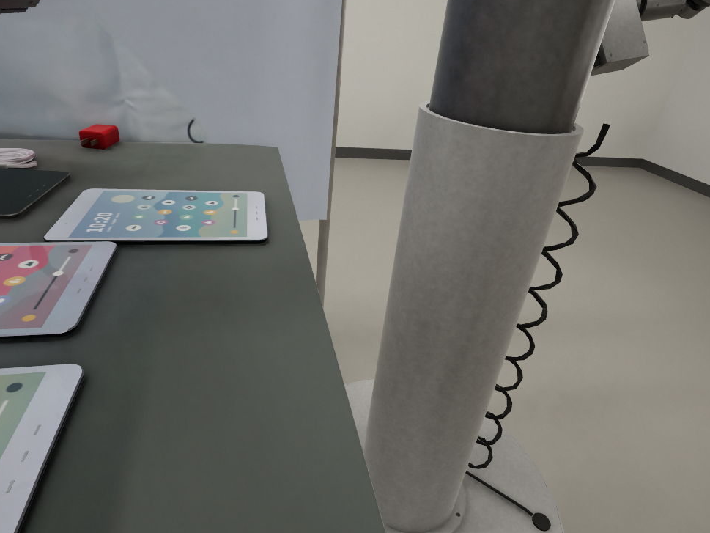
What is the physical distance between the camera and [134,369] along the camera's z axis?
28.4 centimetres

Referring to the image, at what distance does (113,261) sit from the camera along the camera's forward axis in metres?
0.393

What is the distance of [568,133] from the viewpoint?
0.400 m

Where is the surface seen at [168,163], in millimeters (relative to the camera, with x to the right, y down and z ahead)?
(-263, -145, 630)

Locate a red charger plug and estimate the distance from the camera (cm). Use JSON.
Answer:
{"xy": [98, 132], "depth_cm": 64.3}

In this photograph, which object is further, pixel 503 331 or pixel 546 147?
pixel 503 331

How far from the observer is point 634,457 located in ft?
3.939

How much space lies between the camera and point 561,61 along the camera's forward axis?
0.359 m

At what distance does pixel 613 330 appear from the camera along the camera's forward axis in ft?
5.632

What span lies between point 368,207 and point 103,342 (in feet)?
7.539

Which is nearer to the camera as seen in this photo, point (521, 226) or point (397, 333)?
point (521, 226)

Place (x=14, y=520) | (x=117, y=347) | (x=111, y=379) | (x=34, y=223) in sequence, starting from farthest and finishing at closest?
(x=34, y=223), (x=117, y=347), (x=111, y=379), (x=14, y=520)

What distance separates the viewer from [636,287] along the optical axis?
204.0 cm

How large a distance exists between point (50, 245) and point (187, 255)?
0.116m

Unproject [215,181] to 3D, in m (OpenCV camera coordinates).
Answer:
(-0.184, -0.112, 0.587)

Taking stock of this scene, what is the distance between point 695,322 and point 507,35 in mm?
1987

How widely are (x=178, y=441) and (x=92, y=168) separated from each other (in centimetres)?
48.0

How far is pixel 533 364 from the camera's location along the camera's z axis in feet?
4.896
